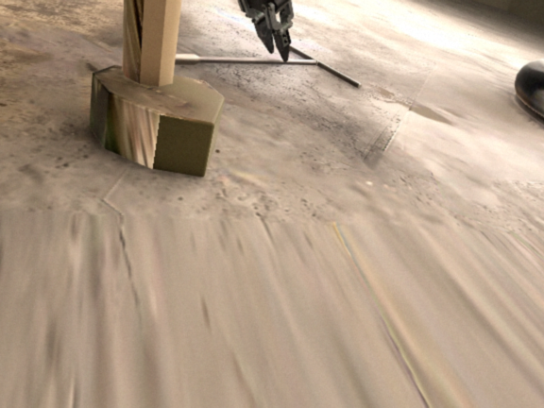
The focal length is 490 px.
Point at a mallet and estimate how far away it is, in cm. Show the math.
Position in the image: (180, 142)
Opposite edges: (97, 70), (222, 95)
Apparent size = sqrt((222 - 97)^2 + (95 - 70)^2) = 127 px
True size: about 10.8 cm
Distance from the camera = focal length * true size / apparent size = 490 * 10.8 / 127 = 41.7 cm
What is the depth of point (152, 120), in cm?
39.2
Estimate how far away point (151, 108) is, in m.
0.39
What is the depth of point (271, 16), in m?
0.67
